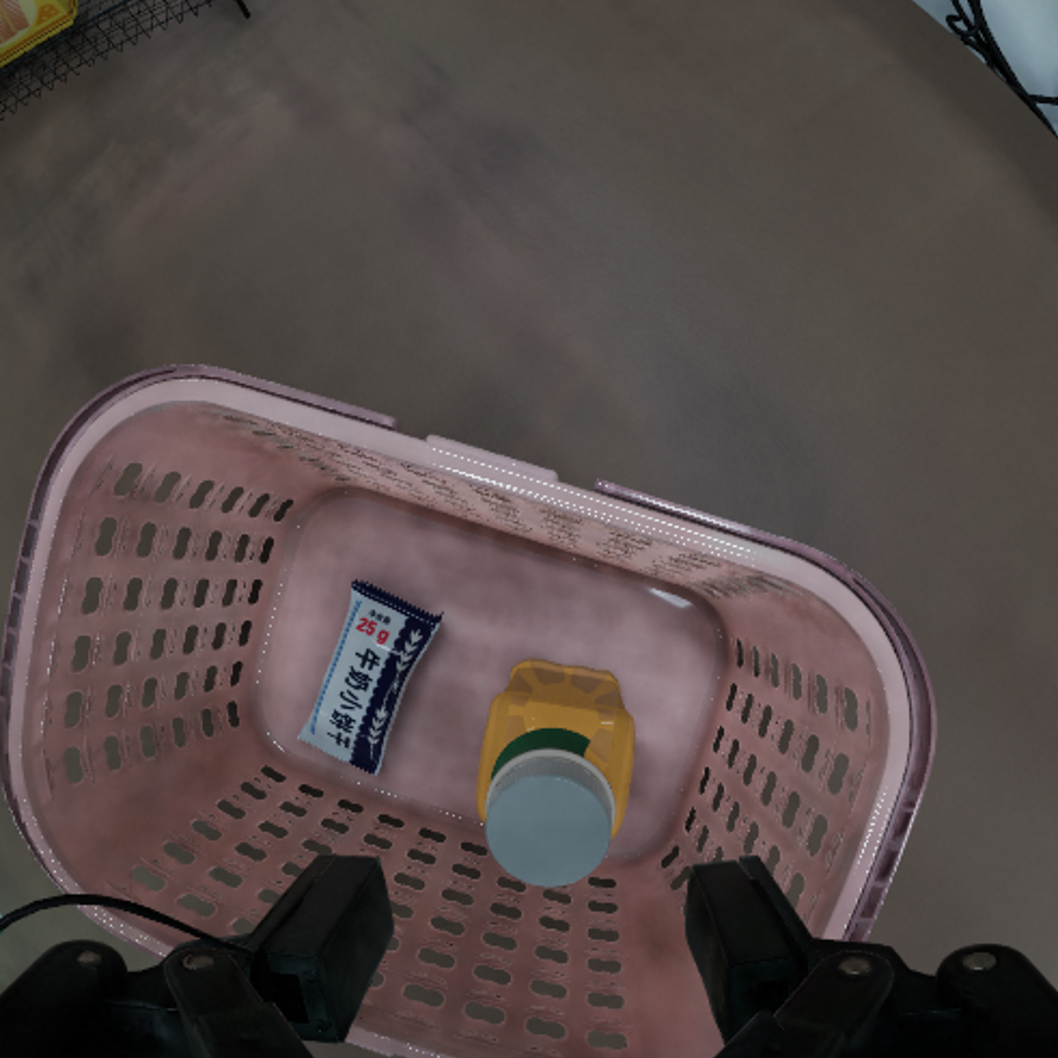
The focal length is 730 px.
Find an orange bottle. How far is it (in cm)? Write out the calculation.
Location: (574, 707)
Endpoints: (484, 736), (633, 757)
Span in pixels = √((633 - 484)² + (757 - 736)²) = 150 px
Real span ≈ 5.4 cm
Depth = focal length × real span / span in pixels = 730 × 5.4 / 150 = 26.3 cm
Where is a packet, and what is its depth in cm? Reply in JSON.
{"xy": [358, 705], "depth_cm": 33.0}
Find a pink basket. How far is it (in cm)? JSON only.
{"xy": [651, 604], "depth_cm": 36.2}
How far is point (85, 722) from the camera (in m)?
0.21
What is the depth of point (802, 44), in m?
0.39
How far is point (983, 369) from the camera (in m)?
0.38
